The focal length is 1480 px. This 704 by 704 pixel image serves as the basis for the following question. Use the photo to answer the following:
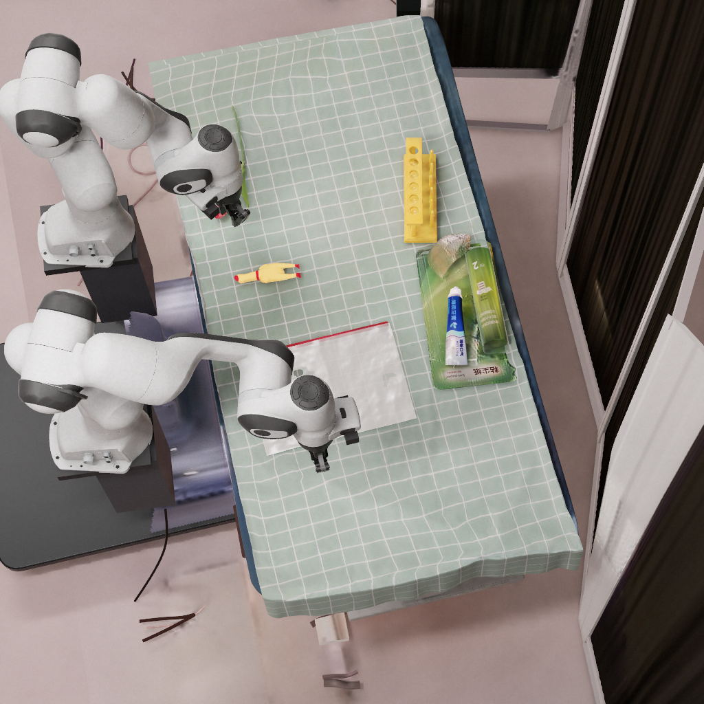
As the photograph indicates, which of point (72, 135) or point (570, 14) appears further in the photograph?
point (570, 14)

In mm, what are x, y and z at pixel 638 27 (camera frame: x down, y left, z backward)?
(-662, -583, -3013)

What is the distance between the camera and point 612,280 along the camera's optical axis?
3.581m

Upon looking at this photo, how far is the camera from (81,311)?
256.7cm

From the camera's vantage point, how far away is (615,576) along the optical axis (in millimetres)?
3196

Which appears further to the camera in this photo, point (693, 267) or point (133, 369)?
point (133, 369)

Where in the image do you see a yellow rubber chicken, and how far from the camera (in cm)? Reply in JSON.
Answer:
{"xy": [269, 271], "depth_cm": 336.2}

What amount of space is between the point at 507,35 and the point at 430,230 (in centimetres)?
82.6

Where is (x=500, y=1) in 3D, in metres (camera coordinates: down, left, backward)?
(-0.907, -0.385, -3.825)

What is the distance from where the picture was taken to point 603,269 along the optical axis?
366.0 centimetres

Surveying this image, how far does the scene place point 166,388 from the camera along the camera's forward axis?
8.430 feet

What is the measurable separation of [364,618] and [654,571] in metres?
1.118

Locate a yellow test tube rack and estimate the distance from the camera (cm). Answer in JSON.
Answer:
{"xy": [418, 190], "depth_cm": 336.9}

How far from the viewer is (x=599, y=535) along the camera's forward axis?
3.163 meters

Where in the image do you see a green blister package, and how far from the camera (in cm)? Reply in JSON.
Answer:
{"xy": [481, 314], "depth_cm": 328.3}

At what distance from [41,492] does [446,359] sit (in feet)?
3.864

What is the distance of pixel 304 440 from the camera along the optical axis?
109.37 inches

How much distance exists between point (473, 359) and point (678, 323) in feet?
3.671

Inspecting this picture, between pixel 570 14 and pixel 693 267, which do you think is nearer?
pixel 693 267

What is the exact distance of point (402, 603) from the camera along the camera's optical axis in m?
3.781
